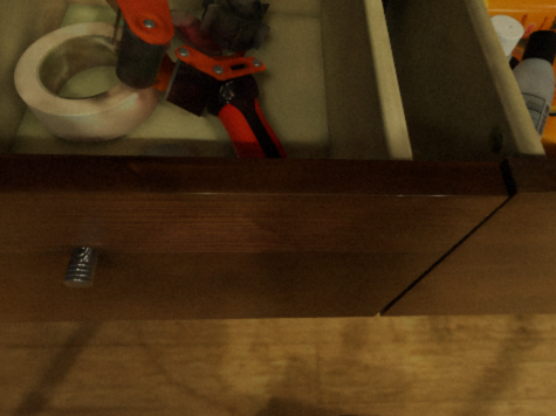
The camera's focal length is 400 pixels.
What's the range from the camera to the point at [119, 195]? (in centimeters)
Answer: 14.5
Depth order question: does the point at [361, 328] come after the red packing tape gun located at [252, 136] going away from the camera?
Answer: Yes
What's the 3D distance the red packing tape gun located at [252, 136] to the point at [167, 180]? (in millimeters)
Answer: 180
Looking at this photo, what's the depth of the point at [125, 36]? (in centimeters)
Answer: 29.4
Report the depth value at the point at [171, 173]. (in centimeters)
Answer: 14.7
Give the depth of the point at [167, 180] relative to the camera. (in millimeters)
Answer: 146
